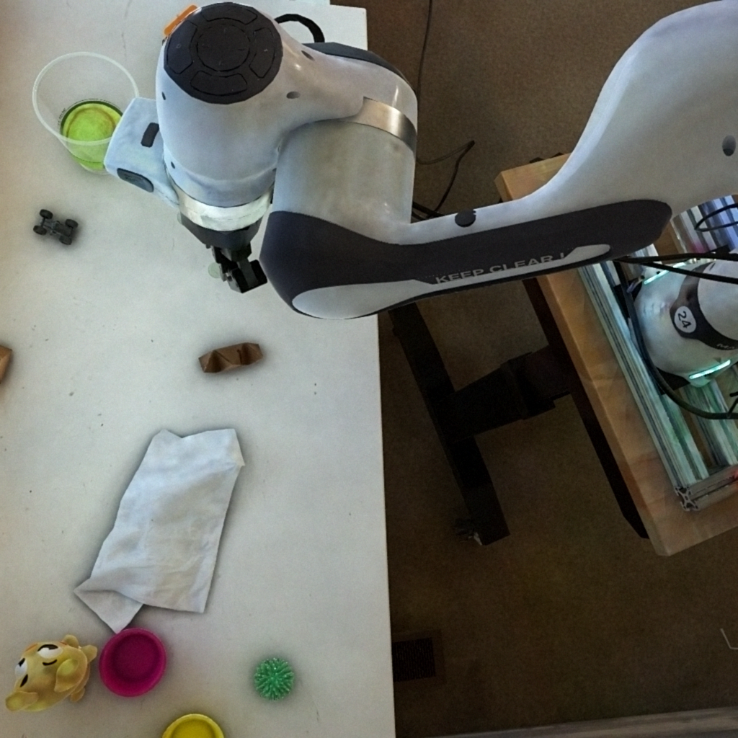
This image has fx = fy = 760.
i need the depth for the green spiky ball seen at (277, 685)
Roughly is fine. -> Roughly 28 in from the viewpoint.
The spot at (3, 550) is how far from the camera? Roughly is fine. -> Depth: 29 in.
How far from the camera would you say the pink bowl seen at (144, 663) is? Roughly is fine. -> 29 in.
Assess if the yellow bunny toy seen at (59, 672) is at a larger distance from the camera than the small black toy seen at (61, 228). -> nope
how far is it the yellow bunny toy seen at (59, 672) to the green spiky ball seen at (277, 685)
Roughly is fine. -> Estimated: 8 in.
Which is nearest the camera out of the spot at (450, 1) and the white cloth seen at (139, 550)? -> The white cloth seen at (139, 550) is closer to the camera.
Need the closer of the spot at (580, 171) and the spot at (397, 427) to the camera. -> the spot at (580, 171)
